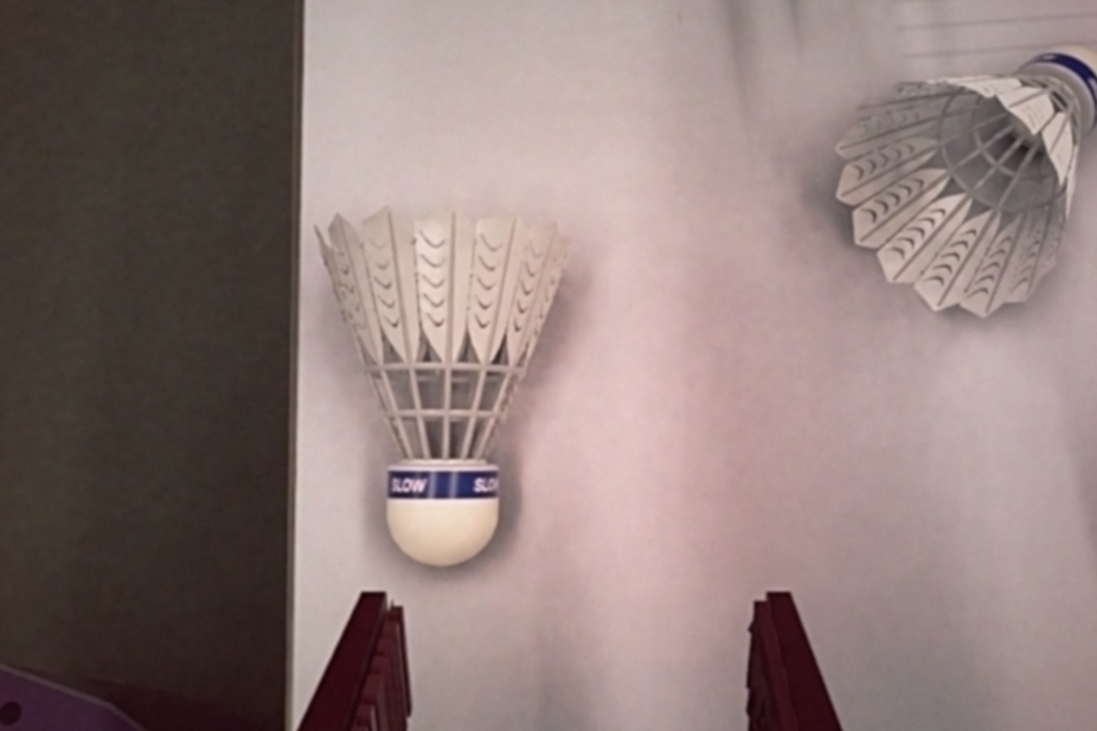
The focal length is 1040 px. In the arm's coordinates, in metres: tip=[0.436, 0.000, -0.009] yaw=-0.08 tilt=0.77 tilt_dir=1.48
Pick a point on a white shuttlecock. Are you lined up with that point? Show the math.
White shuttlecock: pixel (451, 498)
Where the gripper would land if lowered vertically: (583, 687)
Error right in the image ≈ -0.029 m
Error up in the image ≈ 0.039 m
Image right, in the arm's axes = (cos(yaw), sin(yaw)) = (cos(-0.08), sin(-0.08)) = (0.997, -0.080)
Image up, in the arm's axes = (-sin(yaw), cos(yaw)) = (0.080, 0.997)
Move = error right * image right + error up * image up = -0.029 * (0.997, -0.080) + 0.039 * (0.080, 0.997) = (-0.026, 0.041) m
New position = tip + move = (0.436, 0.000) + (-0.026, 0.041) = (0.410, 0.041) m
Length of the move = sqrt((-0.026)^2 + 0.041^2) = 0.049 m
Lined up (within 0.02 m)? 0.049 >= 0.02, so no
